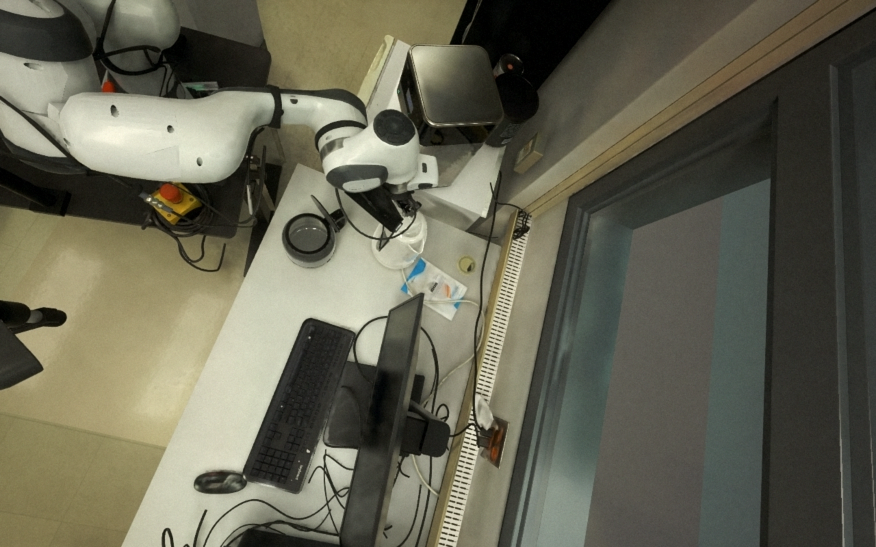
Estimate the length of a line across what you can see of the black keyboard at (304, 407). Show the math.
Actual span ≈ 16.3 cm
Edges: (272, 396), (327, 415)
Apparent span = √((327 − 272)² + (415 − 396)²) = 58 px
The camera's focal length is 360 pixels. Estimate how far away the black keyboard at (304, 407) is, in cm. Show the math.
Distance from the camera = focal length × actual span / apparent span = 360 × 16.3 / 58 = 101.2 cm
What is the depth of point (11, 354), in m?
0.338
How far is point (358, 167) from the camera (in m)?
0.619
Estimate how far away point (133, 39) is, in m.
0.649
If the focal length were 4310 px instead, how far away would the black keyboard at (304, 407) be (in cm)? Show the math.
Distance from the camera = focal length × actual span / apparent span = 4310 × 16.3 / 58 = 1211.3 cm
